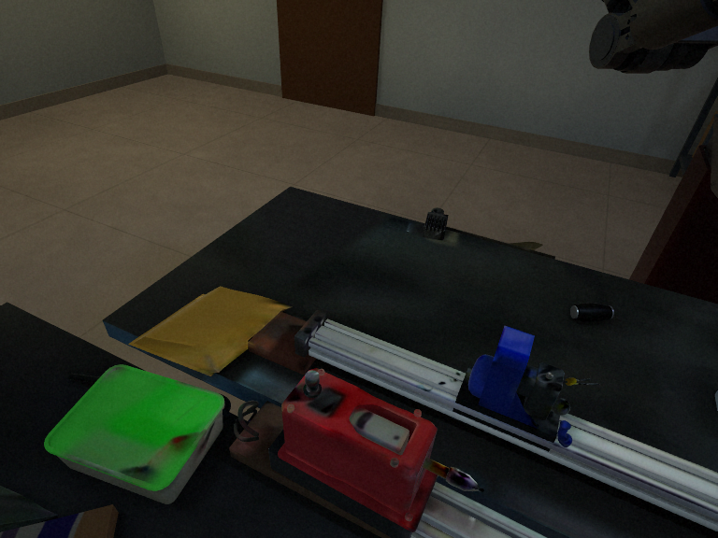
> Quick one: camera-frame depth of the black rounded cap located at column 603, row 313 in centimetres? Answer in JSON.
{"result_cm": 52.3}
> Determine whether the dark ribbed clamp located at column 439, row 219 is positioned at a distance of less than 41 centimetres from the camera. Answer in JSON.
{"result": false}
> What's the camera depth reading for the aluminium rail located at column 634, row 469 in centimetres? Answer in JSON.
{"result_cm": 35.1}
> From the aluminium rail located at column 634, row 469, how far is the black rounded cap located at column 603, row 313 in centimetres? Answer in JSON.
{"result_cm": 21.3}
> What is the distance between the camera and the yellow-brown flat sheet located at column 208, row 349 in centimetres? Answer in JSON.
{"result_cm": 45.2}
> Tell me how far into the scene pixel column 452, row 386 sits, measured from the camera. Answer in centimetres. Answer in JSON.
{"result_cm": 40.3}
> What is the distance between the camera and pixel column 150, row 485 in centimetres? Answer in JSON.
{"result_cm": 32.2}
